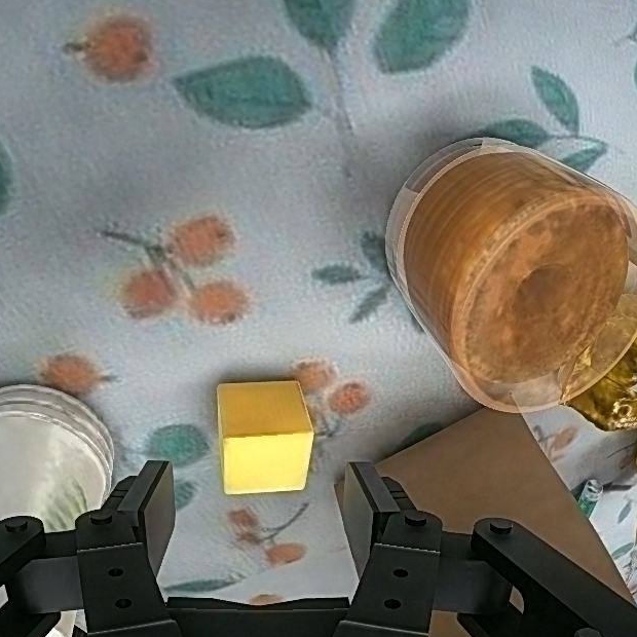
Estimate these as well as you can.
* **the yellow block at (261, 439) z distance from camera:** 195 millimetres
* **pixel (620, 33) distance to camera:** 173 millimetres
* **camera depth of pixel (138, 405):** 218 millimetres
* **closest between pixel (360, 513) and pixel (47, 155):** pixel (360, 513)
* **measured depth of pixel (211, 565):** 291 millimetres
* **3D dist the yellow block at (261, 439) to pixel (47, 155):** 131 millimetres
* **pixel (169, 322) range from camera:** 201 millimetres
